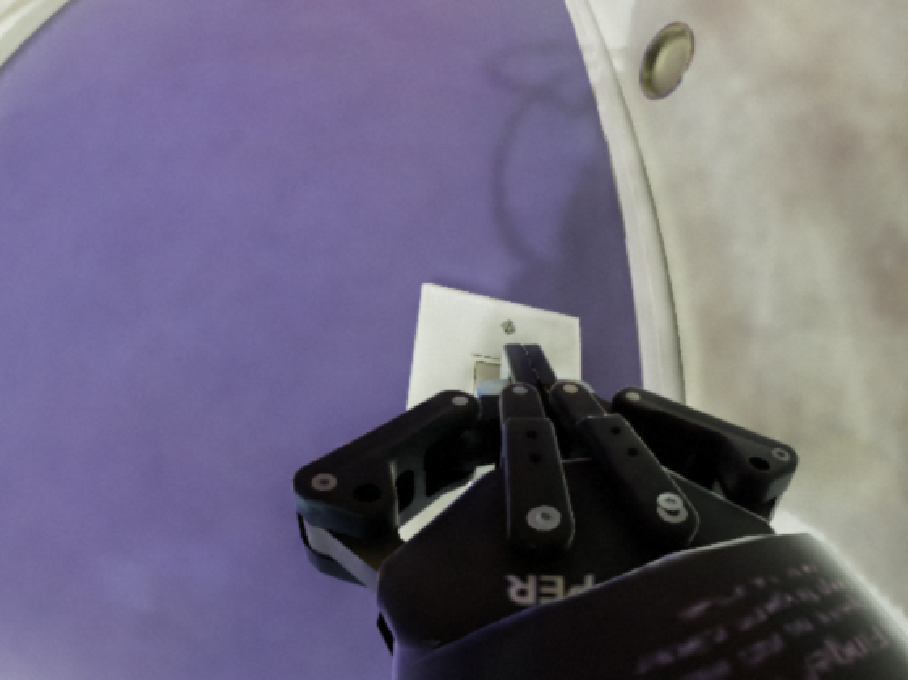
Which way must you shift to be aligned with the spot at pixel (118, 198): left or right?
Left
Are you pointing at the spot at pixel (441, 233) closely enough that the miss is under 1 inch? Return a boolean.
False
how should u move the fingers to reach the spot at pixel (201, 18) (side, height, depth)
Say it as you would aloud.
Left by eight inches, up by eight inches, forward by five inches
